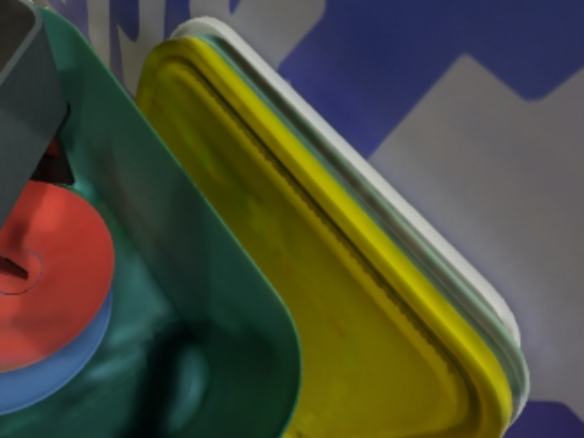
Input: Find the depth of the white lid at <450, 256>. (Unit: centimeters) Digits only.
Output: 21
Input: Which sits in front relative to the camera, the spot at <523, 82> or the green lid at <399, 228>?
Output: spot at <523, 82>
Input: How far away from the viewer does the spot at <475, 350> sit? (Unit: centimeters) Digits only.
Output: 19
Input: how far away is the spot at <503, 274> from the camera in this shot
(Unit: centimeters) Digits only.
Output: 20
Input: Identify whichever of the spot at <6, 297> and the spot at <404, 163> lies farther from the camera.
Output: spot at <6, 297>
Input: Please give distance of the spot at <503, 274> from the green lid at <399, 228>. (Unit: centimeters) Digits only.
Output: 6
Input: In the actual world, the spot at <136, 264> is how far from the white lid at <450, 256>? (Unit: centimeters) Digits only.
Output: 29
Input: What is the depth value of the spot at <170, 348>? (Unit: centimeters) Digits only.
Output: 34
